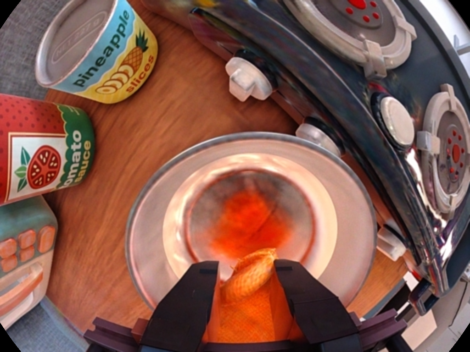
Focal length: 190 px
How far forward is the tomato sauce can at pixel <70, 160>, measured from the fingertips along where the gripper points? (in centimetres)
Roughly 2.4 cm
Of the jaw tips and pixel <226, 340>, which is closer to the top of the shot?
The jaw tips
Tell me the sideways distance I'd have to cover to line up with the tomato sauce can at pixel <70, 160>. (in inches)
Left 4.4 in
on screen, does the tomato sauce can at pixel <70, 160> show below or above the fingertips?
Above
